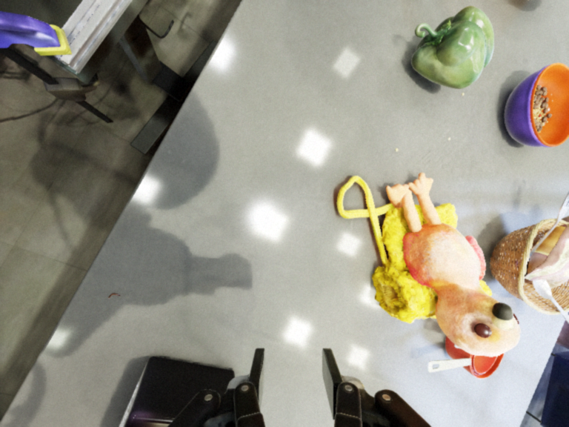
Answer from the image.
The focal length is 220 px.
<question>What's the distance between the wicker basket at (496, 262) and the pink plush toy at (453, 274)? Give it in cm.</question>
<answer>approximately 23.7 centimetres</answer>
<question>please estimate depth for the pink plush toy at (453, 274)
Give it in cm.</question>
<answer>approximately 27.3 centimetres</answer>
<question>For this photo, is the green bell pepper at (436, 53) or the red measuring cups at (456, 353) closer to the camera?</question>
<answer>the green bell pepper</answer>
